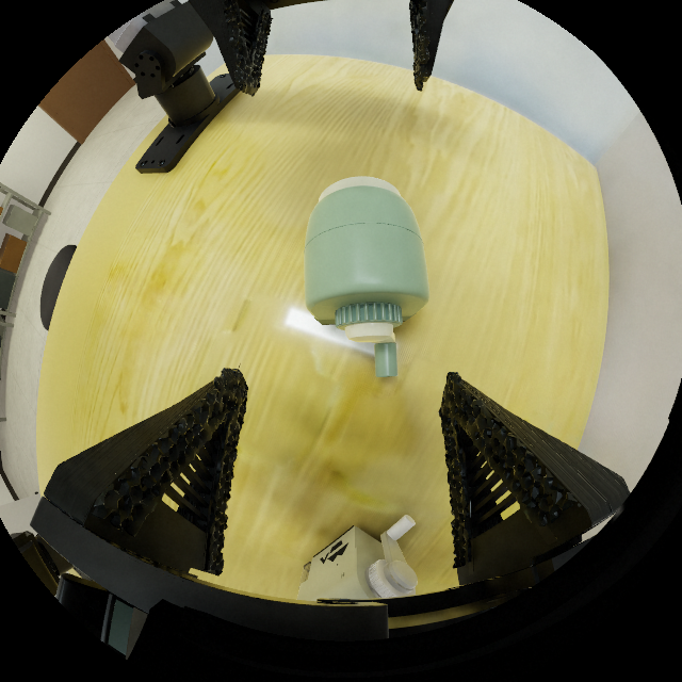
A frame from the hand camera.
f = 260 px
Input: Give me the direct distance from point (243, 431) to point (145, 323).
1) 7 centimetres
2) 25 centimetres
3) 13 centimetres
4) 3 centimetres
Output: 3
Input: Looking at this photo, what's the depth of the green pencil sharpener near (362, 232)?
1) 10 centimetres
2) 6 centimetres
Output: 1
Input: If I'm looking through this camera, how far away is point (131, 419)?
1) 2 centimetres
2) 4 centimetres
3) 18 centimetres
4) 8 centimetres
Output: 3
Input: Is point (145, 323) more distant from the camera than 8 centimetres?
1) No
2) Yes
Output: 2
Input: Find the distance between point (92, 244) and the camera.
1) 44 centimetres
2) 14 centimetres
3) 20 centimetres
4) 30 centimetres
Output: 3
Input: Estimate depth: point (403, 450).
1) 17 centimetres
2) 10 centimetres
Output: 1
